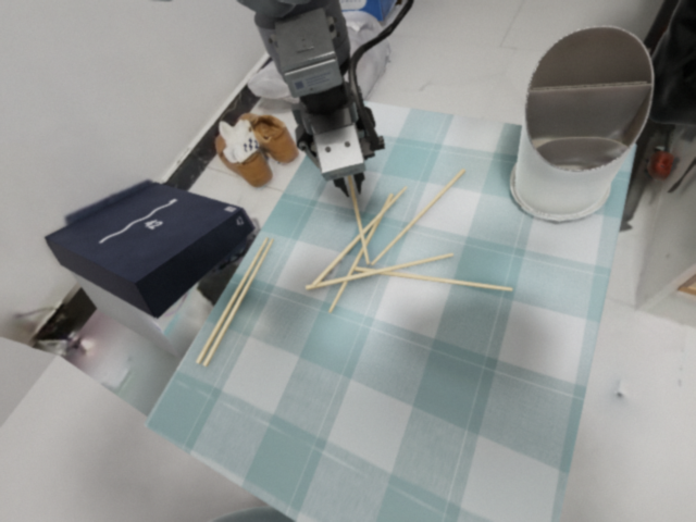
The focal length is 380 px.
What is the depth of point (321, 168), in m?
0.389
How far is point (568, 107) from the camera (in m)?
0.420
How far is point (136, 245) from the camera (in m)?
0.915
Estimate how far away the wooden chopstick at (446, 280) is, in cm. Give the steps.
Physical size ≈ 15.8 cm
Opposite edges: (384, 272), (512, 289)
Size in the image = √((512 − 384)² + (289 − 272)²) = 129 px
Distance from the camera = focal length × physical size / size in the image = 380 × 15.8 / 129 = 46.5 cm
